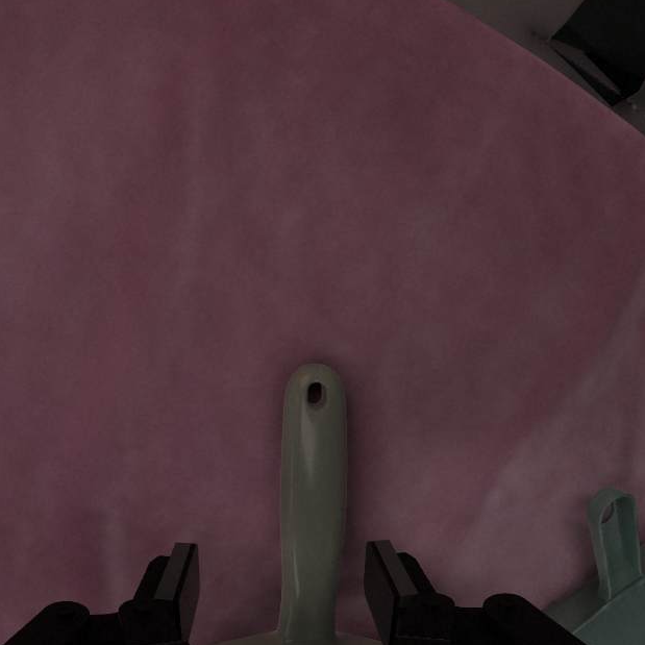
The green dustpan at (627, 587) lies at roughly 21.1cm from the camera.
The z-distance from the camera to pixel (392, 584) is 13.0cm.
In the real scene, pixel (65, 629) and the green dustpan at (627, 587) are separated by 25.5cm, point to point.
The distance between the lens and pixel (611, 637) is 24.8cm.
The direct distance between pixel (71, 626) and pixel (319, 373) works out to 13.5cm.
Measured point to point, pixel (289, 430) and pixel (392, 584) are 8.3cm apart.
